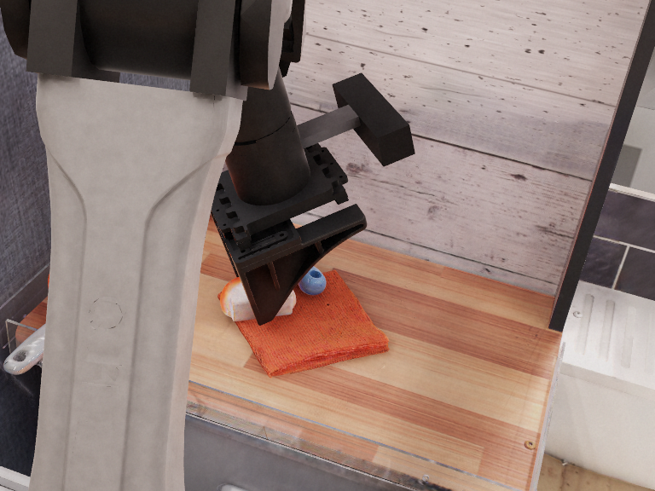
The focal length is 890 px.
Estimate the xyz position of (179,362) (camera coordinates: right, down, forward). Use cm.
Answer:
(-5.4, 4.3, 32.5)

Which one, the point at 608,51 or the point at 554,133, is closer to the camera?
the point at 608,51

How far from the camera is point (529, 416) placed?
0.657 m

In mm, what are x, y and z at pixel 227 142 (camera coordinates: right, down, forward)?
(-36, -37, 319)

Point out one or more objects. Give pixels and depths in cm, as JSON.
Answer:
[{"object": "orange pot", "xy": [21, 361], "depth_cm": 61.0}, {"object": "orange napkin", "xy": [321, 336], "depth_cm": 69.7}]

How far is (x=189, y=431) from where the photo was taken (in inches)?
26.14

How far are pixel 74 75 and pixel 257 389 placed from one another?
39.4 centimetres

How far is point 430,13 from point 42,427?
479 millimetres

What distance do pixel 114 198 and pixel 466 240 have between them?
52.1 centimetres

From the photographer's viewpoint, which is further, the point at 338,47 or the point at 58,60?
the point at 338,47

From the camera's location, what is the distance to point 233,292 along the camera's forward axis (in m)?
0.703

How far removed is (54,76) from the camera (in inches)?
11.55

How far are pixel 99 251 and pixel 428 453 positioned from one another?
0.378 meters

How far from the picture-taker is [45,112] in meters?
0.296

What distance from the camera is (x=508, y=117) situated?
708mm

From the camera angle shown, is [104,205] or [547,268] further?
[547,268]

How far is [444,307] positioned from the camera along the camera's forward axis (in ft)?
2.473

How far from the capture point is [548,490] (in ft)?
2.417
